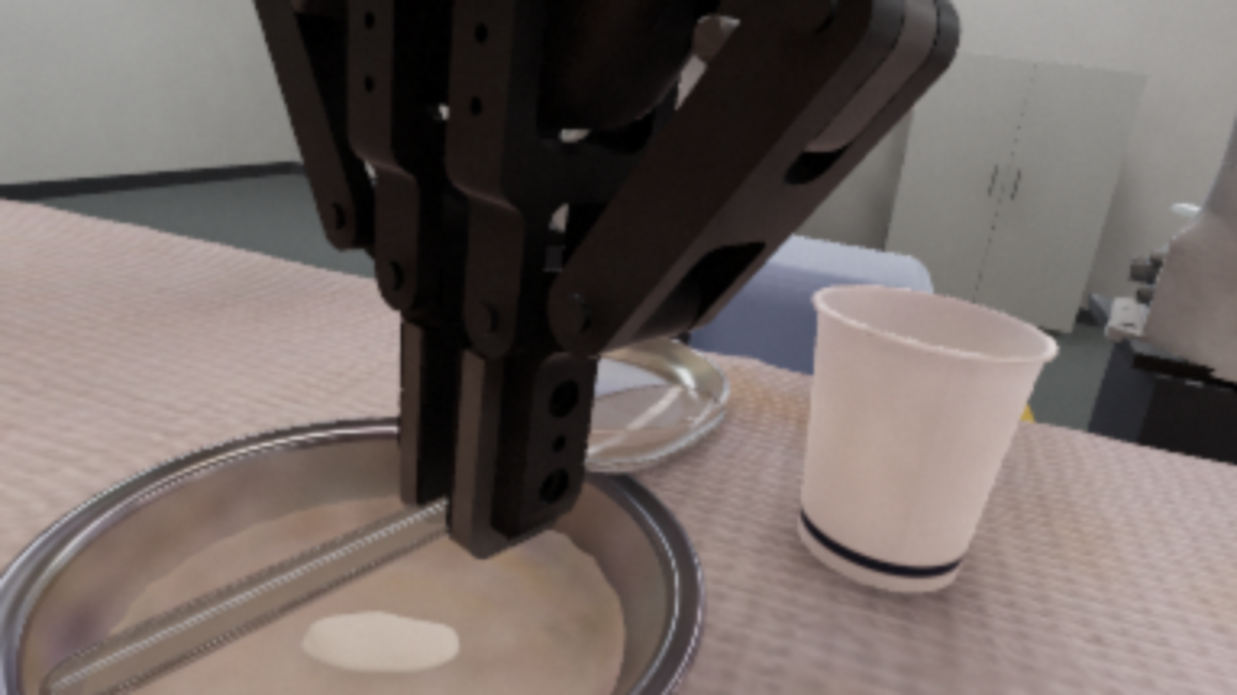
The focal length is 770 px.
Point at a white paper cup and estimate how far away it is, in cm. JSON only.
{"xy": [880, 467], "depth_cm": 23.8}
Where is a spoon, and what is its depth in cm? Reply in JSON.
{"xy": [153, 651], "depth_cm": 9.9}
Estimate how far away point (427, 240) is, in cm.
12.3
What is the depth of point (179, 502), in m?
0.180
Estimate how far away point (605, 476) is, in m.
0.207
